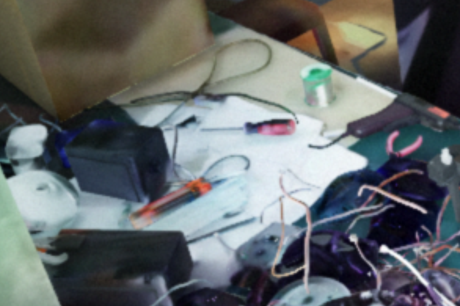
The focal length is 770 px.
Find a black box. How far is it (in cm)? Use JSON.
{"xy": [109, 154], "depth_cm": 114.4}
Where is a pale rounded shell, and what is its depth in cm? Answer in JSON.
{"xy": [288, 302], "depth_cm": 82.8}
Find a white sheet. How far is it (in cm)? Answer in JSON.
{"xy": [310, 127], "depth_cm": 127.3}
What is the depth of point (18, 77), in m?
1.517
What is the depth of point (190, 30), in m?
1.549
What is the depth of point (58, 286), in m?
0.964
